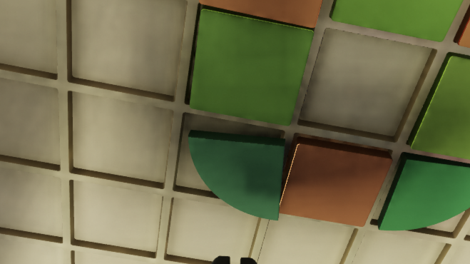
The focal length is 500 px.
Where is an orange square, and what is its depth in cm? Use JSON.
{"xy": [307, 193], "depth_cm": 13.9}
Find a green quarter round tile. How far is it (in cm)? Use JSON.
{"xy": [240, 179], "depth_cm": 13.5}
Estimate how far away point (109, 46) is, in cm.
12.0
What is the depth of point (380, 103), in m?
0.13
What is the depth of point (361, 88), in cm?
12.4
